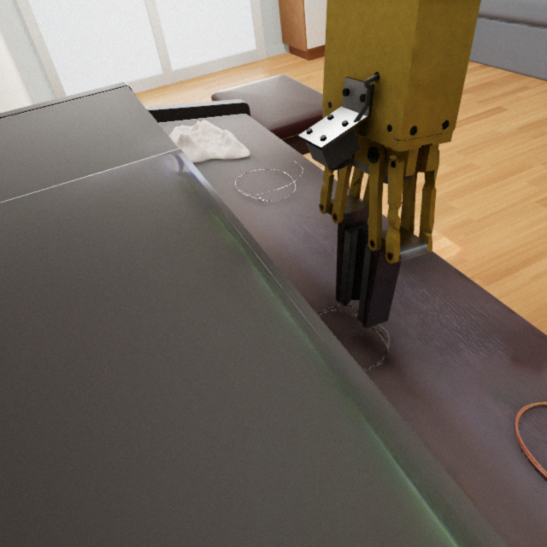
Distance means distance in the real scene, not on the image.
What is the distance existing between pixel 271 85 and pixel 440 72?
5.439 ft

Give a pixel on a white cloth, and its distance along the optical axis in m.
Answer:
[219,144], 0.691 m

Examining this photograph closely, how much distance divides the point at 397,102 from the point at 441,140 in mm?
39

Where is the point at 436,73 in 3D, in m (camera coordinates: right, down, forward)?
(0.085, -0.105, 0.238)

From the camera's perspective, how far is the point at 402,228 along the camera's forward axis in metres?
0.313

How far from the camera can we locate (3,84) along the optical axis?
1800 mm

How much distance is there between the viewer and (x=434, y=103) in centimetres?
24.8

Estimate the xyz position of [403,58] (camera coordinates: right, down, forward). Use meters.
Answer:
(0.066, -0.109, 0.232)

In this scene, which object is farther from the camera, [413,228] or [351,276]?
[351,276]

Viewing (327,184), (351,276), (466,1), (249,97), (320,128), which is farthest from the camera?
(249,97)

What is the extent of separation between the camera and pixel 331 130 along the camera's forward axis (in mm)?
271

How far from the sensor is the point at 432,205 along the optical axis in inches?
11.29

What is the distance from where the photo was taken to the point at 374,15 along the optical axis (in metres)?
0.243

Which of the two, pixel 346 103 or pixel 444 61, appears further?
pixel 346 103

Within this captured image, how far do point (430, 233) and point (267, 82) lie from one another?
5.536ft

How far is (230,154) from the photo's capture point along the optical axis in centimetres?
67.1

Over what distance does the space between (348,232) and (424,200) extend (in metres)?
0.066

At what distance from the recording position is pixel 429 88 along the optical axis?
24.1 centimetres
